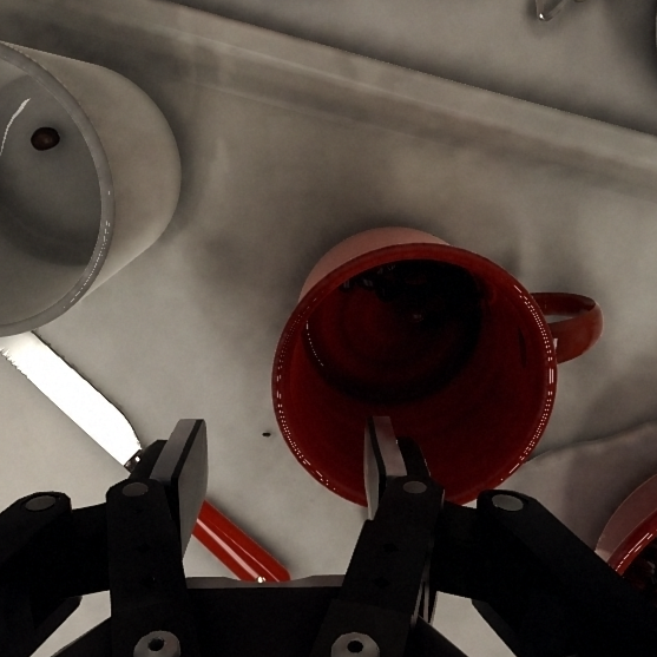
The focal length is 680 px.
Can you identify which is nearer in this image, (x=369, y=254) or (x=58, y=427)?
(x=369, y=254)

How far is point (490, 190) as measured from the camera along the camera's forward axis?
0.908ft

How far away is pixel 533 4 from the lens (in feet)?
0.858

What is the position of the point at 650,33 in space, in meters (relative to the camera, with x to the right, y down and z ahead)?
(0.125, -0.114, 0.265)

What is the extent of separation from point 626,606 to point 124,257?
0.556ft

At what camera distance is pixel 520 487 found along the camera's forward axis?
311 millimetres

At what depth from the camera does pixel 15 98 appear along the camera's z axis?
0.251 meters

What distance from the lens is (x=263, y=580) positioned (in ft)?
1.038

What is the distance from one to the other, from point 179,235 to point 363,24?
0.111 meters

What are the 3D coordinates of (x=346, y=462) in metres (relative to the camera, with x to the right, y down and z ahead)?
(0.006, 0.047, 0.238)

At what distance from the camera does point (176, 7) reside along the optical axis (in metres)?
0.234

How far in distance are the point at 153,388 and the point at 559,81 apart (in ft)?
0.696

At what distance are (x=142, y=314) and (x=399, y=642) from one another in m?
0.223

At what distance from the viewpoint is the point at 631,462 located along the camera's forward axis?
12.18 inches

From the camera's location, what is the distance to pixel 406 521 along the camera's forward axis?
0.132 meters

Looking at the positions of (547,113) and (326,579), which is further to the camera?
(547,113)

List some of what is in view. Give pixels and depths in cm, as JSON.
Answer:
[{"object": "red handled knife", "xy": [120, 440], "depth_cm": 30.2}, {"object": "red mug", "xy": [453, 409], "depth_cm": 27.5}]

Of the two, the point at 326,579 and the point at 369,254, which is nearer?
the point at 326,579
